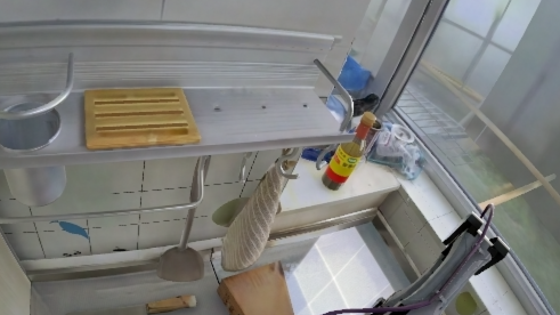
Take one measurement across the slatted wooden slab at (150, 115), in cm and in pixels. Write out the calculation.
Actual size: about 12.6 cm
Endpoints: (84, 119), (191, 114)
Apparent size = sqrt((191 - 84)^2 + (119 - 114)^2) = 107 px
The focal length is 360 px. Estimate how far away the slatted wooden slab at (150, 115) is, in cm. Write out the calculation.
Distance from the camera = focal length * actual size / apparent size = 360 * 12.6 / 107 = 42.4 cm
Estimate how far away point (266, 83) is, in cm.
52.5
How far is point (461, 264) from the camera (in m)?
0.42
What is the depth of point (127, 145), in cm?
36.6
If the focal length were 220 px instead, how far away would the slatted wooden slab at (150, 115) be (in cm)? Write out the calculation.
Distance from the camera = focal length * actual size / apparent size = 220 * 12.6 / 107 = 25.9 cm
